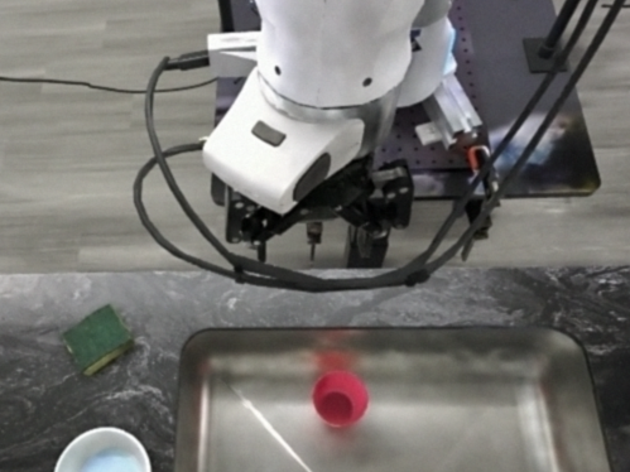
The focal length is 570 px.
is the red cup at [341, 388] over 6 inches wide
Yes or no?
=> No
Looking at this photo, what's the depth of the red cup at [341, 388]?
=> 34.4 inches from the camera.
